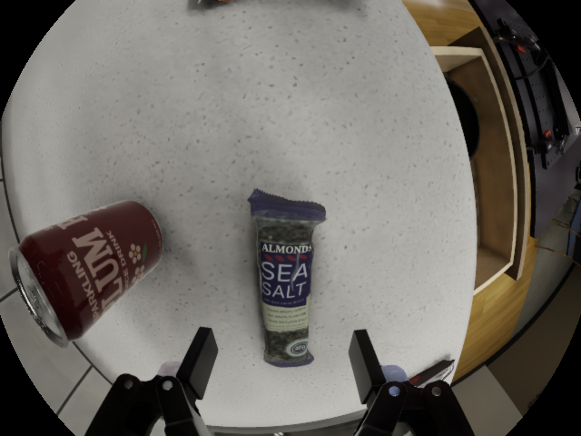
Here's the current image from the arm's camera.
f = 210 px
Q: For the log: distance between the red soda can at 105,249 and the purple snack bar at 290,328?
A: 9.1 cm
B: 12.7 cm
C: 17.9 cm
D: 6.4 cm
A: B
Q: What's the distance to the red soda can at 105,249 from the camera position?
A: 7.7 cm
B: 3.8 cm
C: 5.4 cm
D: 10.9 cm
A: A
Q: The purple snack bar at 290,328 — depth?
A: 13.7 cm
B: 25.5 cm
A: A
